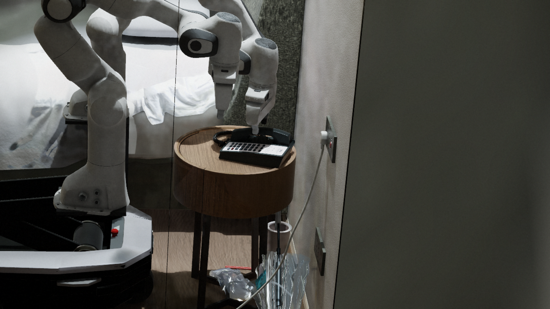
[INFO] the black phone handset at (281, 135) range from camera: 4.5 meters.
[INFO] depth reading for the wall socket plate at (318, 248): 4.4 meters.
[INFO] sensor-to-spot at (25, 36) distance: 5.3 meters.
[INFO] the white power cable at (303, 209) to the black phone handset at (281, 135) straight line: 0.3 meters.
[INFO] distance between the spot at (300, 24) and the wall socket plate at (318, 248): 0.9 meters.
